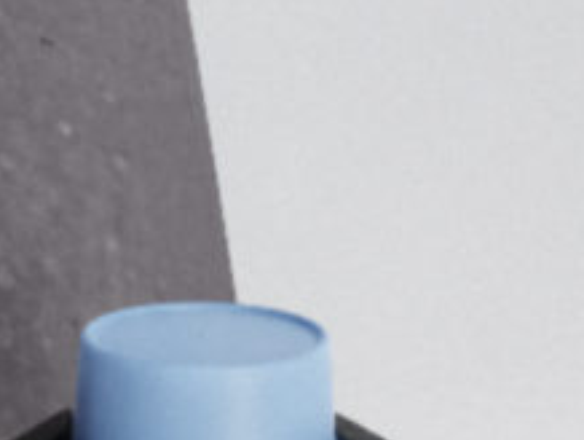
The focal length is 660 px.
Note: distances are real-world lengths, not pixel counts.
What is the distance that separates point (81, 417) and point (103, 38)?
538mm

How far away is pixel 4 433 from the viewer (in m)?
0.39

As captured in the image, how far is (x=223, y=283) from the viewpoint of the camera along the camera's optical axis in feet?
2.38

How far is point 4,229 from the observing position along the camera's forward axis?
1.420ft

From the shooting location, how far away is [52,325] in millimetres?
456

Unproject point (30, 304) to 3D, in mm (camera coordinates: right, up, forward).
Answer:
(-185, -57, 441)

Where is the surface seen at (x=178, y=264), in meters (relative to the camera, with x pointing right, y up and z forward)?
(-0.112, -0.043, 0.645)

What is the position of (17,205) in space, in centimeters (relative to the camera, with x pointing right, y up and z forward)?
(-19.8, 1.4, 45.1)

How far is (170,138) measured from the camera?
2.255 ft

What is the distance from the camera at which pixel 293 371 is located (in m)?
0.13

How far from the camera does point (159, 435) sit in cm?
12.3

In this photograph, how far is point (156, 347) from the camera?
142 mm

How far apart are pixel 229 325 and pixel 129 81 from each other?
52.1 centimetres

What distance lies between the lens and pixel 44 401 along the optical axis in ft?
1.41
